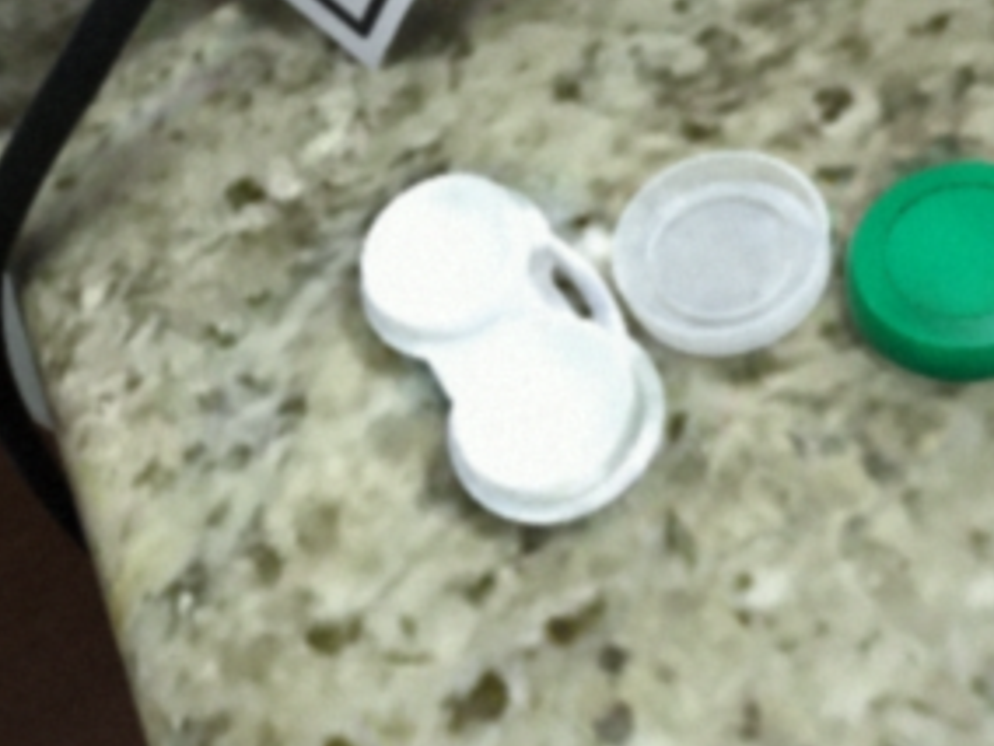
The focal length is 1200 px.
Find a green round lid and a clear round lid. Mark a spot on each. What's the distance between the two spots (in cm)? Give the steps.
Green round lid: pixel (981, 285), depth ≈ 16.0 cm
Clear round lid: pixel (747, 218), depth ≈ 18.3 cm
Difference across the image ≈ 2.9 cm
Depth difference = 18.3 - 16.0 = 2.3 cm
Total distance = sqrt(difference across the image^2 + depth difference^2) = sqrt(2.9^2 + 2.3^2) = 3.7 cm
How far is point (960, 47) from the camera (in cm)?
19.0
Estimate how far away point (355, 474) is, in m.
0.182
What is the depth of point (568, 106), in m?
0.206
